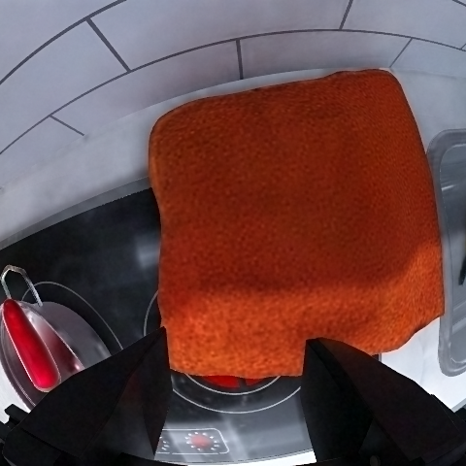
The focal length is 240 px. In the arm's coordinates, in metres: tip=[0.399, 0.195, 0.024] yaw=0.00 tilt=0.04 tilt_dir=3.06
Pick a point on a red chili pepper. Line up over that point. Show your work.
Red chili pepper: at (35, 363)
Going straight down, the gripper lands at: (242, 330)
Gap right in the picture ≈ -0.115 m
Gap up in the picture ≈ -0.031 m
Picture right, in the arm's axes = (cos(yaw), sin(yaw)) = (cos(0.00), sin(0.00)) = (1.000, 0.000)
Picture up, in the arm's axes = (-sin(yaw), cos(yaw)) = (0.000, 1.000)
Move = gap right × picture right + gap up × picture up = -0.115 × (1.000, 0.000) + (-0.031) × (0.000, 1.000) = (-0.115, -0.031) m
New position = tip + move = (0.399, 0.195) + (-0.115, -0.031) = (0.284, 0.164) m
Distance to move = √((-0.115)² + (-0.031)²) = 0.119 m
Lined up before moving (within 0.02 m)? 0.119 ≥ 0.02, so no
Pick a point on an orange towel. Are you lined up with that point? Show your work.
Orange towel: at (306, 167)
Going straight down, the gripper lands at: (242, 330)
Gap right in the picture ≈ 0.027 m
Gap up in the picture ≈ 0.070 m
Picture right, in the arm's axes = (cos(yaw), sin(yaw)) = (cos(0.00), sin(0.00)) = (1.000, 0.000)
Picture up, in the arm's axes = (-sin(yaw), cos(yaw)) = (0.000, 1.000)
Move = gap right × picture right + gap up × picture up = 0.027 × (1.000, 0.000) + 0.070 × (0.000, 1.000) = (0.027, 0.070) m
New position = tip + move = (0.399, 0.195) + (0.027, 0.070) = (0.426, 0.265) m
Distance to move = √(0.027² + 0.070²) = 0.075 m
Lined up (within 0.02 m)? 0.075 ≥ 0.02, so no
